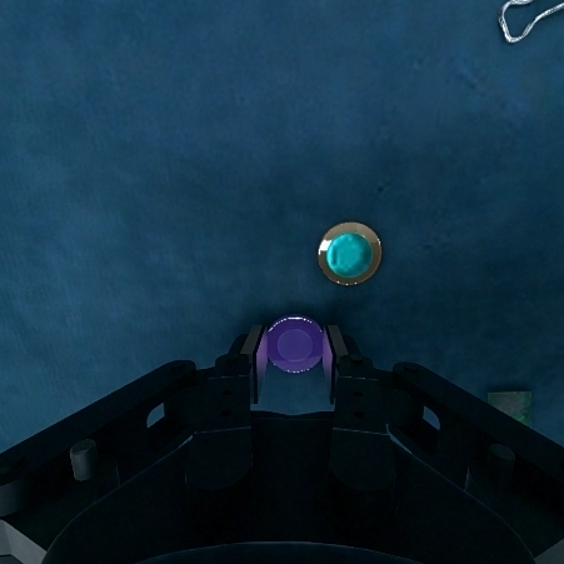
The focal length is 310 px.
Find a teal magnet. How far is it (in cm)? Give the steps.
Pixel: (354, 258)
Edge pixels: (326, 255), (372, 255)
Span in the image = 372 - 326 = 46 px
Actual span ~ 2.1 cm
Depth = focal length * actual span / span in the image = 310 * 2.1 / 46 = 14.2 cm
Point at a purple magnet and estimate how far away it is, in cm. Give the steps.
Pixel: (300, 339)
Edge pixels: (266, 343), (323, 343)
Span in the image = 323 - 266 = 57 px
Actual span ~ 2.8 cm
Depth = focal length * actual span / span in the image = 310 * 2.8 / 57 = 15.2 cm
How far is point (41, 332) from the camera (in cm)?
16.3
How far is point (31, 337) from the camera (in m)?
0.164
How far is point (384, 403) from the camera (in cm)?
10.7
